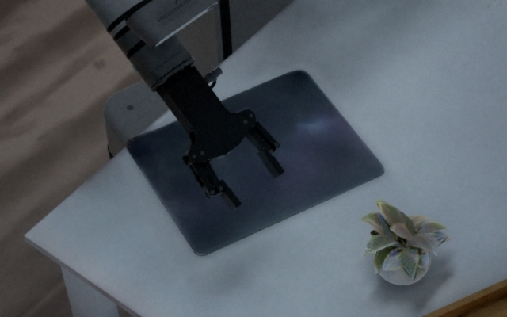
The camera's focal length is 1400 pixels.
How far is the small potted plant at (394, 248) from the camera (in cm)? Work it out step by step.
Actual size ≈ 7.8 cm
Opposite edges: (381, 276), (412, 215)
Apparent size = sqrt((412 - 381)^2 + (276 - 215)^2) = 68 px
Distance from the camera = focal length * actual size / apparent size = 1400 * 7.8 / 68 = 160.6 cm
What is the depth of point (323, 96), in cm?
179.5
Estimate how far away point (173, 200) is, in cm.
168.9
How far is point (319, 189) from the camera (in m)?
1.692
